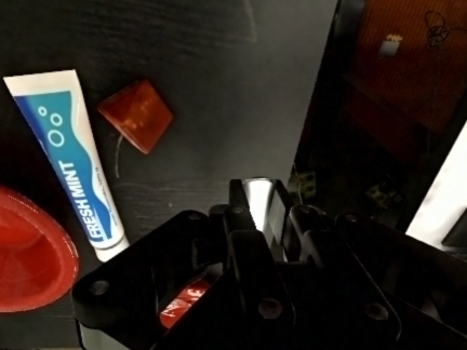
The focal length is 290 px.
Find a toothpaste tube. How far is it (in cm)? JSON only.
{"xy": [96, 207], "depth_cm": 25.7}
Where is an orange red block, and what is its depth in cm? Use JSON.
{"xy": [149, 117], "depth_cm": 22.1}
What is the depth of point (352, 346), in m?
0.069
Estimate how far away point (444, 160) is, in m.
0.396
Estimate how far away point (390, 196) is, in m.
1.221
